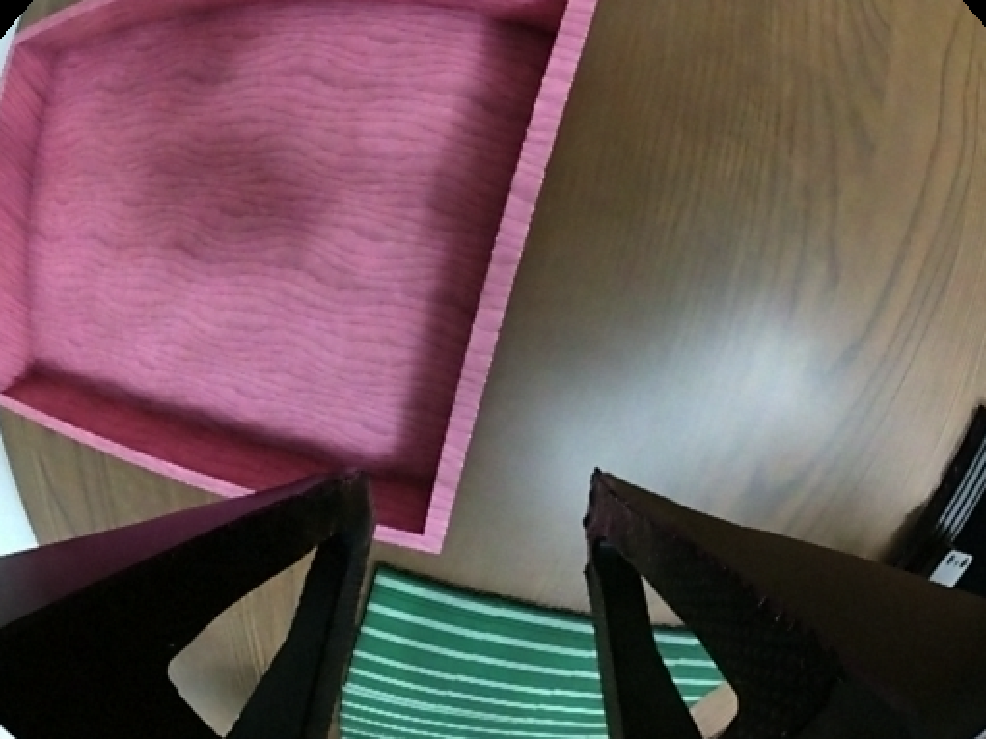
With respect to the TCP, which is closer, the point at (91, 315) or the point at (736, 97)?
The point at (736, 97).
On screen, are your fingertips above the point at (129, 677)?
Yes.
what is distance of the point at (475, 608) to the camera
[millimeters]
235 millimetres.
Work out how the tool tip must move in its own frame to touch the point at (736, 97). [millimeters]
103 millimetres right, 120 millimetres up, 99 millimetres forward.
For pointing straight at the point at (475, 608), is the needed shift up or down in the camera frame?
Down.
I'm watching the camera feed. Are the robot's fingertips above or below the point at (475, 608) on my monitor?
Above.
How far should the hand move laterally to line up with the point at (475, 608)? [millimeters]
9 millimetres left.
